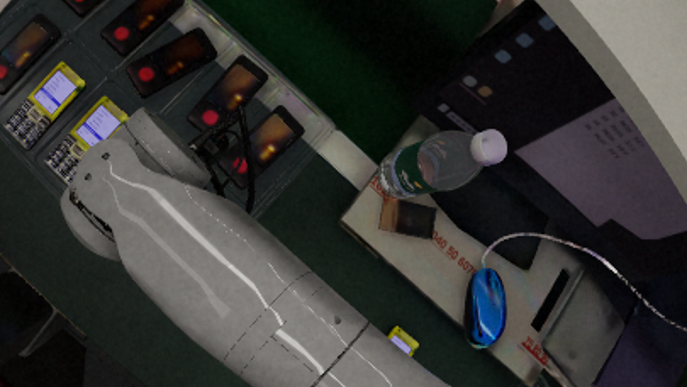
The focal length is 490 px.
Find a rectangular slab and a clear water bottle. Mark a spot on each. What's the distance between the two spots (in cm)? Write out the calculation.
Rectangular slab: at (273, 143), depth ≈ 67.8 cm
Clear water bottle: at (435, 158), depth ≈ 52.7 cm
Gap across the image ≈ 18.6 cm
Depth gap = 67.8 − 52.7 = 15.1 cm
Straight-line distance = √(gap across the image² + depth gap²) = √(18.6² + 15.1²) = 24.0 cm
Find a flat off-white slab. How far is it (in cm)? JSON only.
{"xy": [438, 262], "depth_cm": 69.0}
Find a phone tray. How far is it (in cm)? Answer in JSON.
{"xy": [111, 84], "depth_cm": 65.1}
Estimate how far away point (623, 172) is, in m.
0.49
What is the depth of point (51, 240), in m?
0.61
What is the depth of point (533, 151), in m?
0.56
